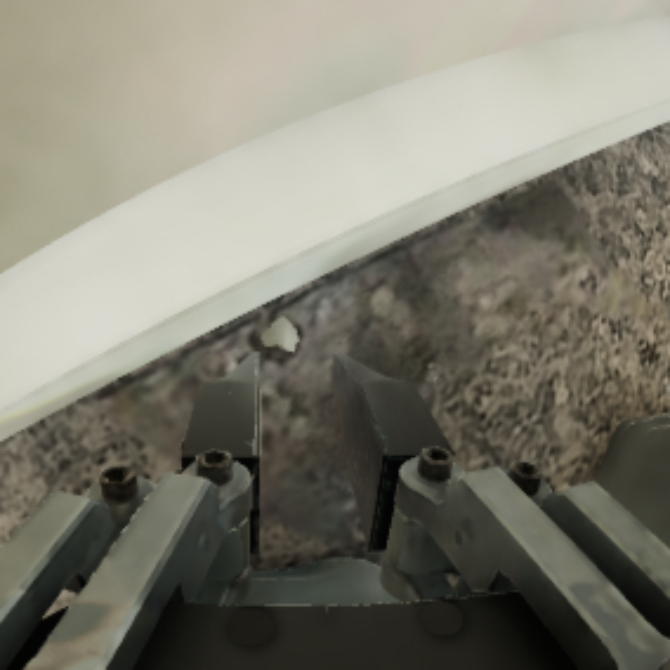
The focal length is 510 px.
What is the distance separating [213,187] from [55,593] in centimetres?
10.6

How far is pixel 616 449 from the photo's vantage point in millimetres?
167

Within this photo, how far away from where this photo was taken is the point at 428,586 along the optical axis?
71mm

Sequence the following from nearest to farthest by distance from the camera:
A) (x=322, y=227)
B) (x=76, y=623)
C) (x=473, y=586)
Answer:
(x=76, y=623) < (x=473, y=586) < (x=322, y=227)

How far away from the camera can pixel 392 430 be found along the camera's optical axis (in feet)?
0.279

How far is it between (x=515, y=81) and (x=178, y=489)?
0.151m

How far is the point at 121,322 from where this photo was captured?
0.118 meters

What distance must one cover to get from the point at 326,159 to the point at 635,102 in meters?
0.116

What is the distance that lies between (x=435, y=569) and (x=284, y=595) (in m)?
0.079

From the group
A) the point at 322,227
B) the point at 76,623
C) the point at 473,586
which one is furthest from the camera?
the point at 322,227

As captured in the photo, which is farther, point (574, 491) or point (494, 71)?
point (494, 71)

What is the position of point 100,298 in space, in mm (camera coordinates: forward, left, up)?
(118, 58, 10)

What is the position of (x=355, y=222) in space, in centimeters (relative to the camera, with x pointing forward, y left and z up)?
(12.9, -0.5, 2.8)

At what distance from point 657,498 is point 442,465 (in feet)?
0.391

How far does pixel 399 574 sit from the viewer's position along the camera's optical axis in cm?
7.4

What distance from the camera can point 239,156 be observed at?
0.128 metres

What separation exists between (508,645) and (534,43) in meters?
0.171

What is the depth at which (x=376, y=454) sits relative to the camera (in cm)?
8.2

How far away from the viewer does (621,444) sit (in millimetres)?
166

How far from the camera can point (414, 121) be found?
13.5cm

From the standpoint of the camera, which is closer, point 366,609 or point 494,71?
point 366,609

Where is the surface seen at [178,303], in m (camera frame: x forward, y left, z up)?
(0.121, 0.038, 0.008)
